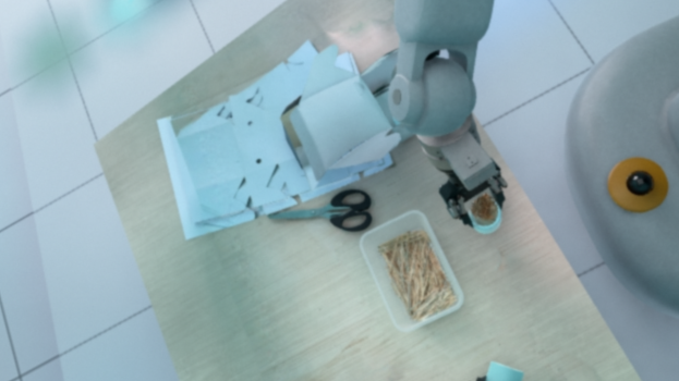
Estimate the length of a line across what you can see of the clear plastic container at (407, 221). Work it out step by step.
True size: about 17.9 cm
Edge pixels: (386, 222), (433, 319)
Apparent size = sqrt((433 - 386)^2 + (319 - 222)^2) = 108 px
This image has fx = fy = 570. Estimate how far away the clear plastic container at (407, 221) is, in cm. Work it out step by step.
Distance = focal length * true size / apparent size = 570 * 17.9 / 108 = 94.5 cm
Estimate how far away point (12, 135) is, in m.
1.63
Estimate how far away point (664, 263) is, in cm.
93.5
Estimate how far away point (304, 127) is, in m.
0.98
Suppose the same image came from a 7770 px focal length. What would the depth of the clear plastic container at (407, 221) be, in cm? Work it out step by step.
Distance = focal length * true size / apparent size = 7770 * 17.9 / 108 = 1287.8 cm
